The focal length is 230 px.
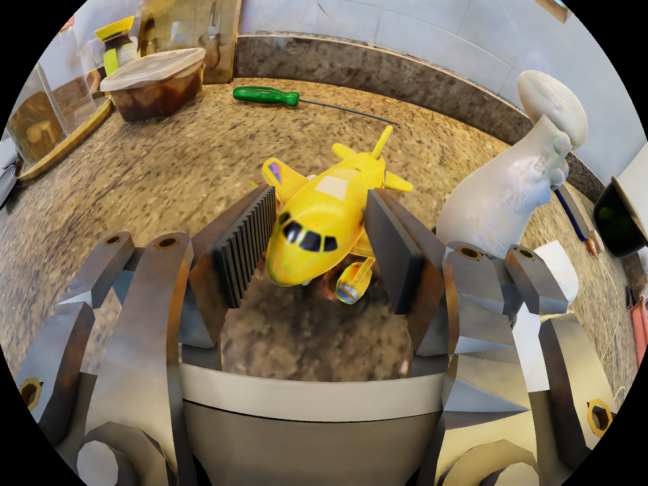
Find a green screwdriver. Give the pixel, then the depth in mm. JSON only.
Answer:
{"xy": [275, 97], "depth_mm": 236}

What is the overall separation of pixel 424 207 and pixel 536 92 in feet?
0.444

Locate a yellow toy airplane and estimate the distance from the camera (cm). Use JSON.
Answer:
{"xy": [321, 212], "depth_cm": 10.2}

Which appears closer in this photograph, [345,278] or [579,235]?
[345,278]

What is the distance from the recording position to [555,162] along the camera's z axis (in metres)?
0.072

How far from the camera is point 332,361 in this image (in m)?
0.119

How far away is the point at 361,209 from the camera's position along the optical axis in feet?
0.377

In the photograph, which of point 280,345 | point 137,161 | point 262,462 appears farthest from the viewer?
point 137,161

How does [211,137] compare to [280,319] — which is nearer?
[280,319]

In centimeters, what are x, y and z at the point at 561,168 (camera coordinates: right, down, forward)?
(13.3, -4.2, 7.7)

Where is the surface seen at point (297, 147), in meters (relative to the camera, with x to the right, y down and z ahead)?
(-0.025, -0.091, 0.209)

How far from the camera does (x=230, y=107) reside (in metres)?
0.241

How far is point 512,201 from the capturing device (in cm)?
9.3

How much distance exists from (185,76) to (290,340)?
1.052 ft

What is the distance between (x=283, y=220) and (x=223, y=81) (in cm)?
32.8

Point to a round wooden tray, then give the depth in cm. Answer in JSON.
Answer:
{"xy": [104, 99], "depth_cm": 25.2}

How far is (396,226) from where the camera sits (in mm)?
67

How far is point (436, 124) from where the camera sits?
0.292 meters

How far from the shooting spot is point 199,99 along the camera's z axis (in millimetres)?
252

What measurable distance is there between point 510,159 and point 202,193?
8.27 inches
